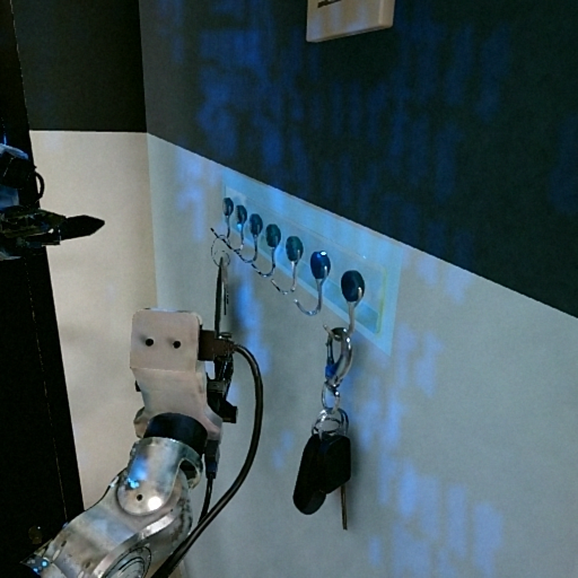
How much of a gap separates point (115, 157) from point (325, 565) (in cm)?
87.9

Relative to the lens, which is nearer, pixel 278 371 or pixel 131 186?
pixel 278 371

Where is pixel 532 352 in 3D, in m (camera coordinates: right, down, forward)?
(0.093, 0.024, 0.189)

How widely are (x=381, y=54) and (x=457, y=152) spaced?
80mm

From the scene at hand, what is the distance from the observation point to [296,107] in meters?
0.356

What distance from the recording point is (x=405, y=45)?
0.238 metres

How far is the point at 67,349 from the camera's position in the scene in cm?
110.6

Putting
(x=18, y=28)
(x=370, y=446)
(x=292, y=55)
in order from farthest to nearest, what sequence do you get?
(x=18, y=28), (x=292, y=55), (x=370, y=446)

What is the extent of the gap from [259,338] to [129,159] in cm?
69.1

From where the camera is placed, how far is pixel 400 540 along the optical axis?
290 millimetres

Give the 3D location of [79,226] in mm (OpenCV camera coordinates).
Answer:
(-283, -85, 665)

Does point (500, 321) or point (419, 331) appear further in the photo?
point (419, 331)

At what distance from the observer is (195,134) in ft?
2.097

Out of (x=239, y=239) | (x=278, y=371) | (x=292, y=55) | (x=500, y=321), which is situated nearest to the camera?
(x=500, y=321)

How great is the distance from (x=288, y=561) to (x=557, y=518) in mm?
359

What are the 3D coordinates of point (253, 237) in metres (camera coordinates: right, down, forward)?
(-0.033, -0.047, 0.455)

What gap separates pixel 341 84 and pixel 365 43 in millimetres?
31

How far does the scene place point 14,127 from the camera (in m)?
0.921

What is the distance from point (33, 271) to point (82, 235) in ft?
1.420

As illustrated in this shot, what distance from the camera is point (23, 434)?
1.132 metres

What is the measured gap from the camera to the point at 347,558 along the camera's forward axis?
1.176ft

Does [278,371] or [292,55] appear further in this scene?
[278,371]

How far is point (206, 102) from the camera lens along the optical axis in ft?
1.895
